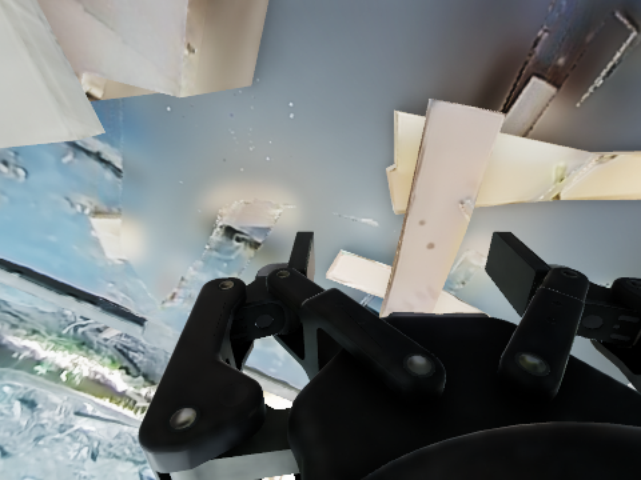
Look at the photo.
Could you work out the distance between the long narrow lath at <370, 278> and the yellow board at <573, 172>?
About 9.3 in apart.
How far into the scene is point <604, 295>, counting from the camera?
About 4.2 in.
From the camera's point of view, is the long narrow lath at <370, 278> or point <417, 358> farther away?
The long narrow lath at <370, 278> sits farther back.
Which is the far one, point <600, 307> or the pinkish board at <437, 222>?
I'd go with the pinkish board at <437, 222>.
Between point <202, 47> and the yellow board at <573, 172>, which is nearer the lens?
Going with point <202, 47>.
Say the depth of point <406, 184>.
Looks like 13.0 in.
what depth is point <239, 334> at
Its depth is about 4.4 in.
